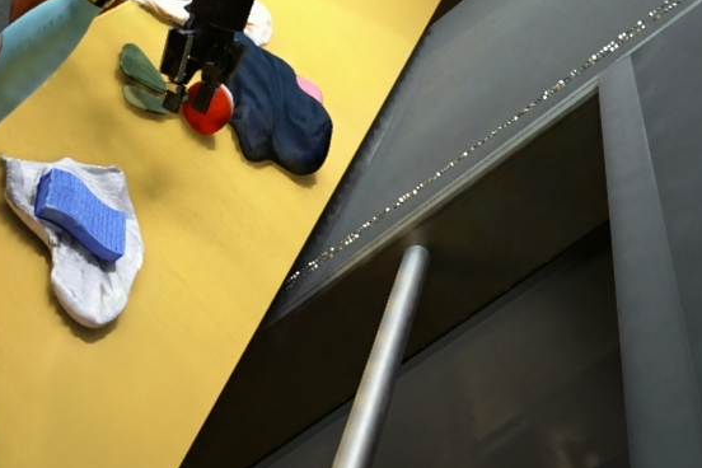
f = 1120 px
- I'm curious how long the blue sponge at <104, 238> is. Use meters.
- ~0.11 m
